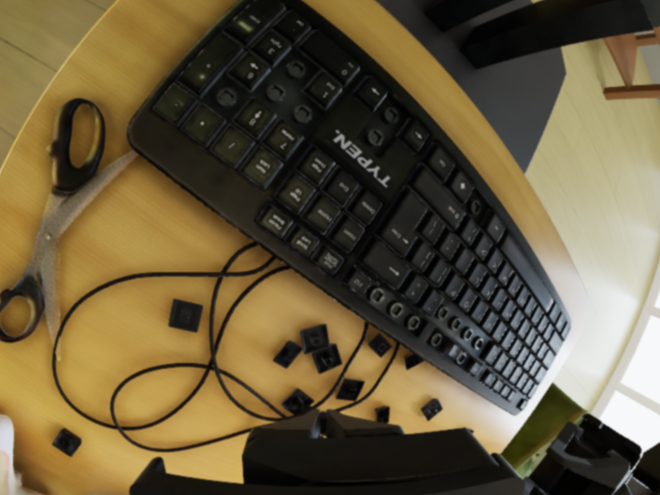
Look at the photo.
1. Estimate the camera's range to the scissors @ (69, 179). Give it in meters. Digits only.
0.140
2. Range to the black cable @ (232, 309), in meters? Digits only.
0.192
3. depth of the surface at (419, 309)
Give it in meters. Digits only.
0.222
